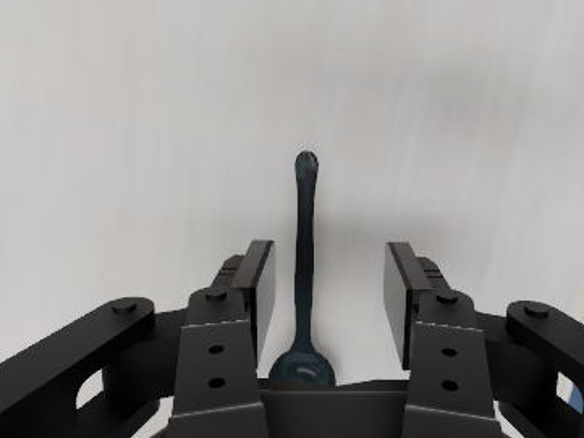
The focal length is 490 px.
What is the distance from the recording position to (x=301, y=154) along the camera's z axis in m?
0.19

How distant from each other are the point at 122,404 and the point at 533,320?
0.09m

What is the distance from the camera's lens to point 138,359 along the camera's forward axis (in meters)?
0.11

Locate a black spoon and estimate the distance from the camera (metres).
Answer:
(292, 367), 0.221 metres

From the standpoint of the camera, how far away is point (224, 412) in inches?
2.63

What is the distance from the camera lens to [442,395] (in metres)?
0.07

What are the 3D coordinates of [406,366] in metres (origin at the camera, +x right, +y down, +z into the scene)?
(0.029, 0.036, 0.125)

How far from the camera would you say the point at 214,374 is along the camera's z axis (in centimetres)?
7.9

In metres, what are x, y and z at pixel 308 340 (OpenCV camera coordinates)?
(0.008, 0.049, 0.211)

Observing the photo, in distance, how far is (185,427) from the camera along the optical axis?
0.07m

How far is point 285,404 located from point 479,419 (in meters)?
0.03

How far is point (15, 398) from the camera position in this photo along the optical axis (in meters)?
0.08

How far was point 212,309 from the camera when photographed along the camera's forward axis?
109 millimetres
